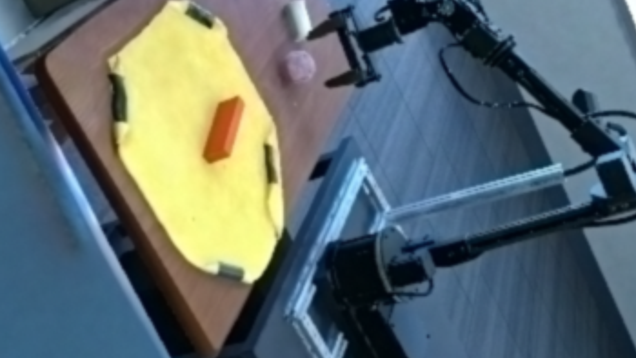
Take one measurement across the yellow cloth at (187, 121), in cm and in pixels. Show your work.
Real size: about 29.0 cm
Edge pixels: (141, 31), (263, 270)
Apparent size = sqrt((263 - 141)^2 + (270 - 31)^2) = 268 px
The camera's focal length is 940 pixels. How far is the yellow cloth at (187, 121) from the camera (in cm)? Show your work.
Distance from the camera = focal length * real size / apparent size = 940 * 29.0 / 268 = 101.7 cm
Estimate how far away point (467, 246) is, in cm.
113.2
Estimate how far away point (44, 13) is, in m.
1.00
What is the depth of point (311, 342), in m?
1.16
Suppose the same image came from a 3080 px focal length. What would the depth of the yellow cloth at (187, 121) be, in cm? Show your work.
Distance from the camera = focal length * real size / apparent size = 3080 * 29.0 / 268 = 333.3 cm
